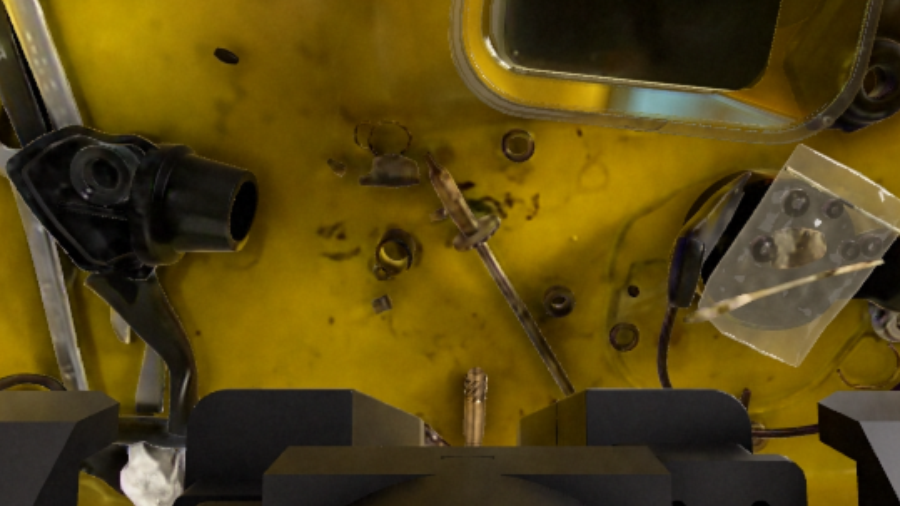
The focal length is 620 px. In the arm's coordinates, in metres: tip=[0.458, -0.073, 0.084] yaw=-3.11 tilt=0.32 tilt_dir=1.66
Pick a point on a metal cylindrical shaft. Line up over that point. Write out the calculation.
Metal cylindrical shaft: pixel (475, 409)
Going straight down, the gripper lands at: (468, 347)
Offset right in the image ≈ 0.002 m
Offset up in the image ≈ -0.020 m
Image right, in the arm's axes = (cos(yaw), sin(yaw)) = (cos(-3.11), sin(-3.11)) = (-1.000, -0.032)
Image up, in the arm's axes = (-sin(yaw), cos(yaw)) = (0.032, -1.000)
Move = offset right × image right + offset up × image up = 0.002 × (-1.000, -0.032) + (-0.020) × (0.032, -1.000) = (-0.003, 0.020) m
New position = tip + move = (0.458, -0.073) + (-0.003, 0.020) = (0.455, -0.053) m
Distance to move = √((-0.003)² + 0.020²) = 0.02022 m
Lined up before the move (within 0.02 m)? 0.02022 ≥ 0.02, so no
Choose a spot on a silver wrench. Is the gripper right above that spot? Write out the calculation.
Silver wrench: pixel (35, 52)
Going straight down, the gripper lands at: (468, 347)
Offset right in the image ≈ -0.135 m
Offset up in the image ≈ 0.105 m
Image right, in the arm's axes = (cos(yaw), sin(yaw)) = (cos(-3.11), sin(-3.11)) = (-1.000, -0.032)
Image up, in the arm's axes = (-sin(yaw), cos(yaw)) = (0.032, -1.000)
Move = offset right × image right + offset up × image up = -0.135 × (-1.000, -0.032) + 0.105 × (0.032, -1.000) = (0.138, -0.101) m
New position = tip + move = (0.458, -0.073) + (0.138, -0.101) = (0.596, -0.174) m
Distance to move = √(0.138² + (-0.101)²) = 0.171 m
Lined up (within 0.02 m)? 0.171 ≥ 0.02, so no
